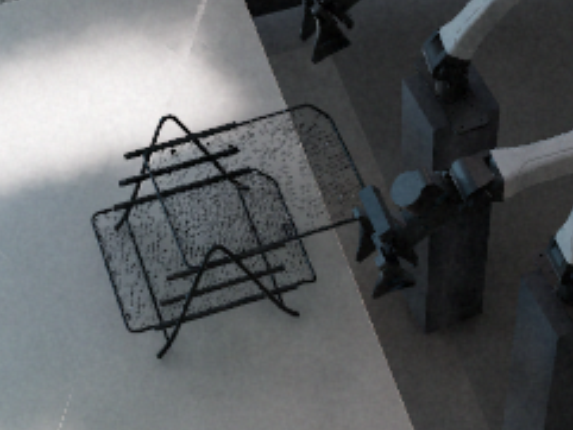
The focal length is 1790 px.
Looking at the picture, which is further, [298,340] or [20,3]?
[20,3]

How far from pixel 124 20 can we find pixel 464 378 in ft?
3.586

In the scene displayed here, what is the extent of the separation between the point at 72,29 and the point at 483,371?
1179 millimetres

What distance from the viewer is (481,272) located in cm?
388.2

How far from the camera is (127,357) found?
3.133 m

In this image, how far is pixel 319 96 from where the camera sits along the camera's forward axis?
4.409 m

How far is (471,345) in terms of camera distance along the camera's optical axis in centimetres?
398.1

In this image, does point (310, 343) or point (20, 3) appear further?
point (20, 3)

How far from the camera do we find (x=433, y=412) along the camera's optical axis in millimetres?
3888

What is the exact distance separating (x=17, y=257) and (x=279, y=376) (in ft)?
1.790

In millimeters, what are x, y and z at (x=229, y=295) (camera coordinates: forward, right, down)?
(3200, -102, 145)

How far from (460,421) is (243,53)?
0.955 m

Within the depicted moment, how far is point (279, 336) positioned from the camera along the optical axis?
3.147m

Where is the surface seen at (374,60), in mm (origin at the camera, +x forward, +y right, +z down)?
(4469, 220, -387)

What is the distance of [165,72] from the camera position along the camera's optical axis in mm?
3508

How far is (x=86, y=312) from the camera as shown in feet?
10.468

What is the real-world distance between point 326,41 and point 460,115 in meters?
0.398

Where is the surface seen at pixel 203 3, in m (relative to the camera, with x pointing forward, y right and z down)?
(3.609, -0.169, -0.429)

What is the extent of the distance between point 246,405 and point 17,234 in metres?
0.564

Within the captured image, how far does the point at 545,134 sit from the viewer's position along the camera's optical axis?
14.154 feet
